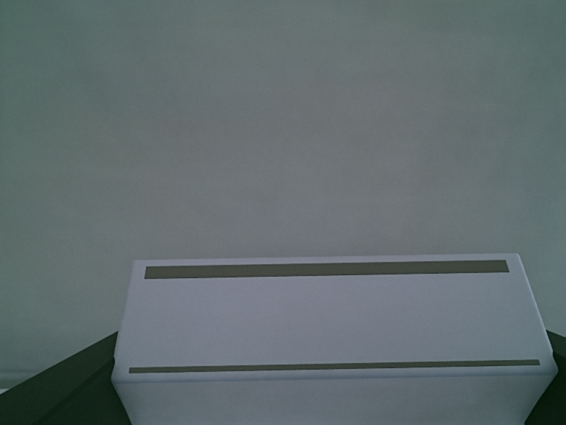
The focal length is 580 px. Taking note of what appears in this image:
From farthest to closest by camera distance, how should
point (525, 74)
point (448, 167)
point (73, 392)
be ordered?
point (448, 167) > point (525, 74) > point (73, 392)

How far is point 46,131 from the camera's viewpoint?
0.138 meters

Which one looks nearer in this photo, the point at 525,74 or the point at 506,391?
the point at 506,391

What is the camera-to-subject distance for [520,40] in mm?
119

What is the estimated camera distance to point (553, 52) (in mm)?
121

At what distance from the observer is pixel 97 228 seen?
6.54 inches

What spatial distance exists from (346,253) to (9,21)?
0.108 metres

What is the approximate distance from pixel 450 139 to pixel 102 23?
8.3cm

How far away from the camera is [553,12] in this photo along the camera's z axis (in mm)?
114

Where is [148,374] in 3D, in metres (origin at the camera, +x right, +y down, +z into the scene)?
(-0.021, 0.025, 0.090)

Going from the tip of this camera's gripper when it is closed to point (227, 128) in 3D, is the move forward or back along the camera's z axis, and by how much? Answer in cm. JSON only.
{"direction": "forward", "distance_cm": 2.7}

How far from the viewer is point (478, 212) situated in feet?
0.529

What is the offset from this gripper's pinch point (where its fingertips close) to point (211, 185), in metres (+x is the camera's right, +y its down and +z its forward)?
(-0.026, -0.034, 0.042)

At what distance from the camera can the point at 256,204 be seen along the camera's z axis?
0.519 feet

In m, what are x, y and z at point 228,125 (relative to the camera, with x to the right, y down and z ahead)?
(-0.013, -0.020, 0.136)

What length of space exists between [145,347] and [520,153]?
0.102 m

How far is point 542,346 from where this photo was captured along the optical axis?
0.093 metres

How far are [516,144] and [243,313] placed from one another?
3.33 inches

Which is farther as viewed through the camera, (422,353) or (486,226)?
(486,226)

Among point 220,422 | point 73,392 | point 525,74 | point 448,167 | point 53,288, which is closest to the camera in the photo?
point 73,392

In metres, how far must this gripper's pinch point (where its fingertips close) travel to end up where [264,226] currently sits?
0.061

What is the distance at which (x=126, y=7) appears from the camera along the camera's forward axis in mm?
113

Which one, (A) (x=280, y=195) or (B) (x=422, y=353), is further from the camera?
(A) (x=280, y=195)

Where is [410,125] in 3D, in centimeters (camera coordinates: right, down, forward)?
(3.0, -2.0, 13.6)

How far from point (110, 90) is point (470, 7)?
7.7 cm

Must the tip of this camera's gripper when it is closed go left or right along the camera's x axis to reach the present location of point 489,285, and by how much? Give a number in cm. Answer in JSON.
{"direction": "right", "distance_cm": 2.8}
